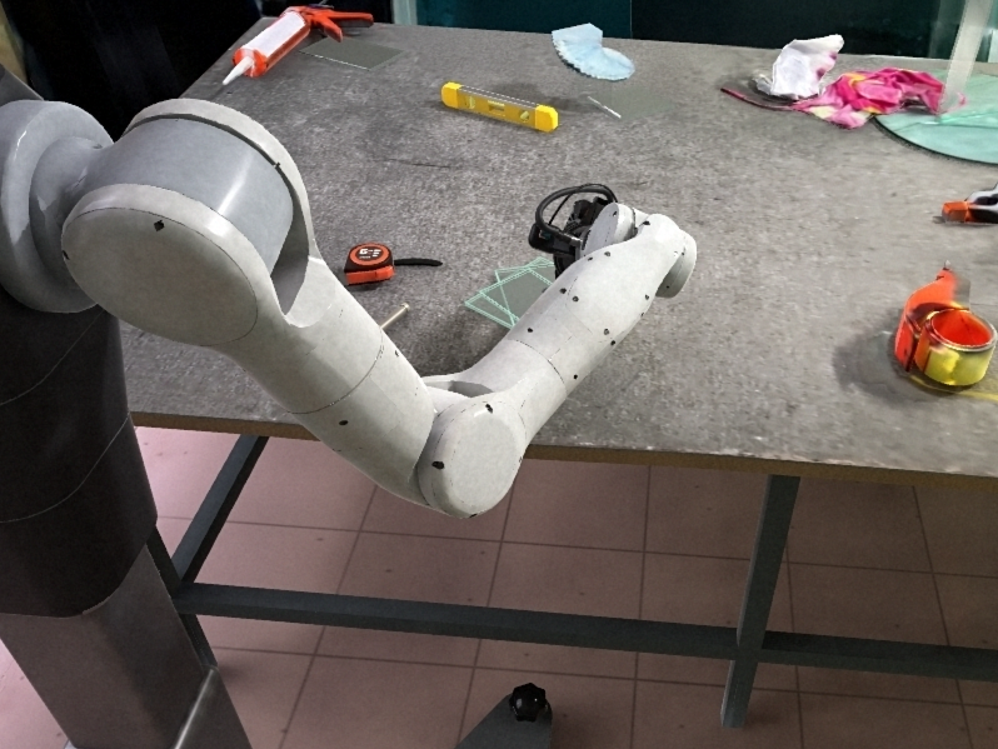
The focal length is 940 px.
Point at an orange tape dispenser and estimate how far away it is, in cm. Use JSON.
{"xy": [946, 313], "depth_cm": 118.7}
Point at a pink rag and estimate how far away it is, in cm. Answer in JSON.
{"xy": [854, 89], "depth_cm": 176.4}
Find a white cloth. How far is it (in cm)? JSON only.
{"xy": [797, 80], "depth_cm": 177.8}
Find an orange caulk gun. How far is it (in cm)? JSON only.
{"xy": [268, 51], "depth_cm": 178.0}
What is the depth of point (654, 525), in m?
1.997
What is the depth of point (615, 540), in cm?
196.3
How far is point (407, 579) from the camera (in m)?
1.868
